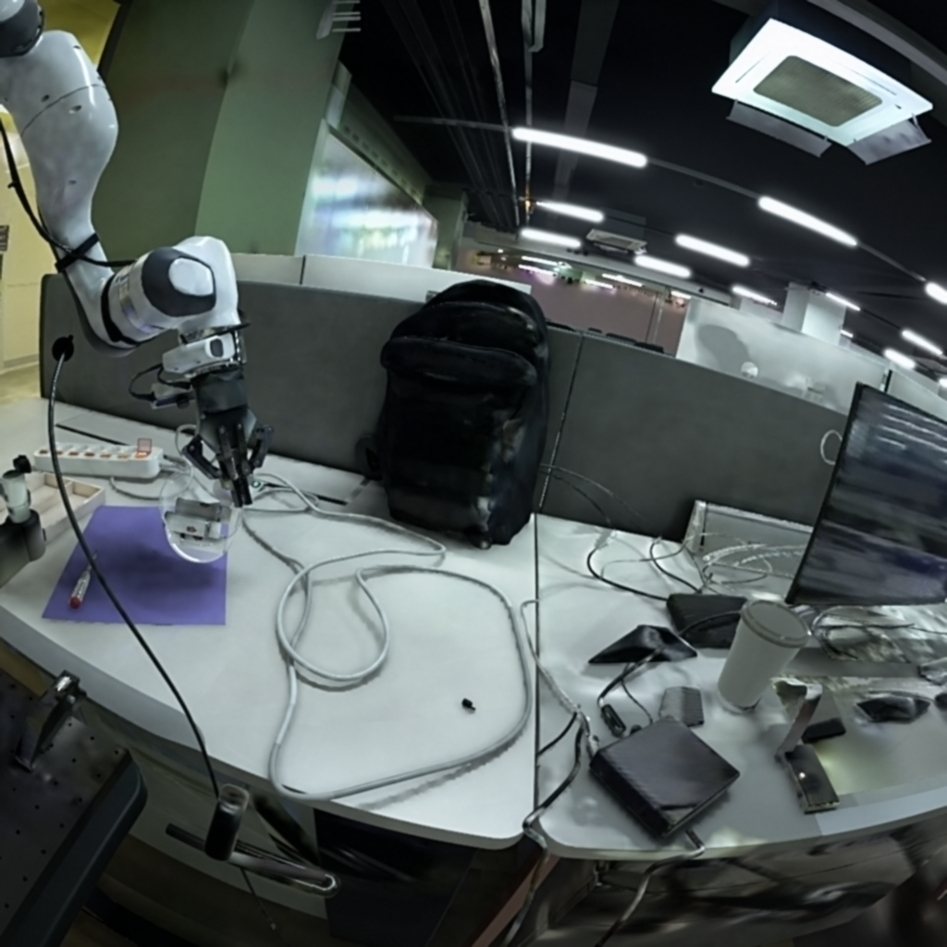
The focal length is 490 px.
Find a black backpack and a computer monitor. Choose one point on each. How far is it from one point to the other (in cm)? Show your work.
Black backpack: at (472, 360), depth ~ 76.7 cm
Computer monitor: at (872, 531), depth ~ 62.2 cm
Difference across the image ~ 73.1 cm
Depth difference = 76.7 - 62.2 = 14.5 cm
Total distance = sqrt(difference across the image**2 + depth difference**2) = sqrt(73.1**2 + 14.5**2) = 74.5 cm
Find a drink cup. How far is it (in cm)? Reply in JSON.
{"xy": [747, 661], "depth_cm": 51.0}
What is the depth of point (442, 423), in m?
0.839
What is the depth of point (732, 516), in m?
1.004
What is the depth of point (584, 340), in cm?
93.6
